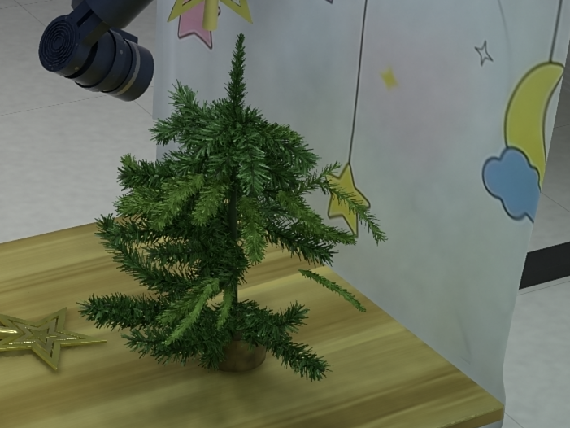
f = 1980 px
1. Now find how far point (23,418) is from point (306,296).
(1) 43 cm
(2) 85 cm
1
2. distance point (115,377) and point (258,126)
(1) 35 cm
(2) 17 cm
1
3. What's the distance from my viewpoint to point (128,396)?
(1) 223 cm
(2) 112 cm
1
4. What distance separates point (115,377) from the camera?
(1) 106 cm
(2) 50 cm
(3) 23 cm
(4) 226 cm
4
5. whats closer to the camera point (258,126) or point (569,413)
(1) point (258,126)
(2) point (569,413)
1
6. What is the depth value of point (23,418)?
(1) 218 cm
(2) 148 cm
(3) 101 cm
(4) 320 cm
1
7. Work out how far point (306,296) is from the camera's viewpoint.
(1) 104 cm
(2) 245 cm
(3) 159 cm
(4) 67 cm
2
